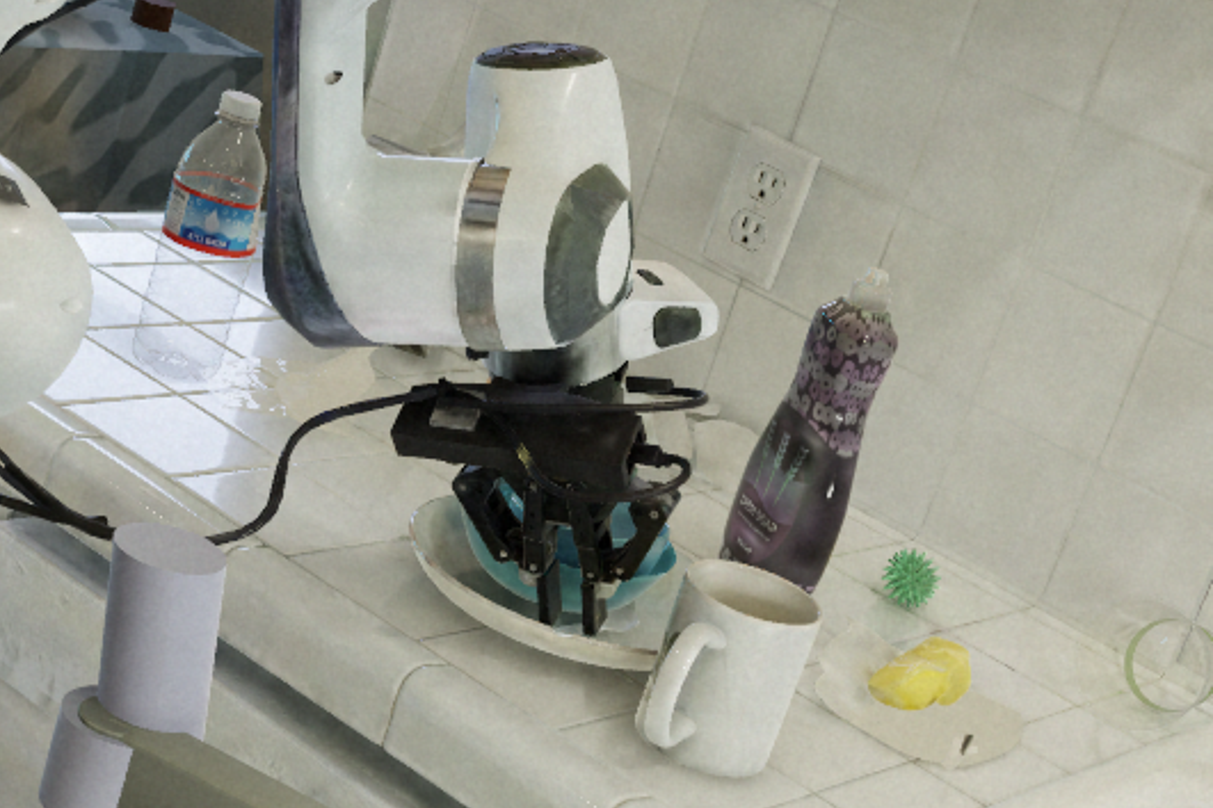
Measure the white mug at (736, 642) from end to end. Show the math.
True span ≈ 12.8 cm
Opposite edges: (691, 769), (762, 570)
Span in the image = √((762 - 691)² + (769 - 570)²) = 211 px
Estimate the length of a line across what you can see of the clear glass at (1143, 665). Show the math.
True span ≈ 9.3 cm
Opposite edges: (1143, 595), (1143, 734)
Span in the image = 734 - 595 = 139 px
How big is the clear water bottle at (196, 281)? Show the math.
True span ≈ 18.7 cm
Opposite edges: (173, 378), (238, 116)
Span in the image = √((238 - 173)² + (378 - 116)²) = 270 px
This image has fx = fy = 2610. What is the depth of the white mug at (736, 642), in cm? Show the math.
Distance = focal length × true span / span in the image = 2610 × 12.8 / 211 = 158.3 cm
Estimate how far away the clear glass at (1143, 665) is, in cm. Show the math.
Distance = focal length × true span / span in the image = 2610 × 9.3 / 139 = 174.6 cm
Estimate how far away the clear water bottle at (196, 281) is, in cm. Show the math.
Distance = focal length × true span / span in the image = 2610 × 18.7 / 270 = 180.8 cm
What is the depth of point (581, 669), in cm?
157.7
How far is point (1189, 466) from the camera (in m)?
1.85
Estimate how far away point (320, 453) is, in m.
1.78
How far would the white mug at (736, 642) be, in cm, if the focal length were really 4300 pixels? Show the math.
Distance = focal length × true span / span in the image = 4300 × 12.8 / 211 = 260.9 cm
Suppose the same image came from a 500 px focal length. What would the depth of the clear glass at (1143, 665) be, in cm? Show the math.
Distance = focal length × true span / span in the image = 500 × 9.3 / 139 = 33.5 cm
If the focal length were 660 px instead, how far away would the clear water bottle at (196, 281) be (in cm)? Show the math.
Distance = focal length × true span / span in the image = 660 × 18.7 / 270 = 45.7 cm
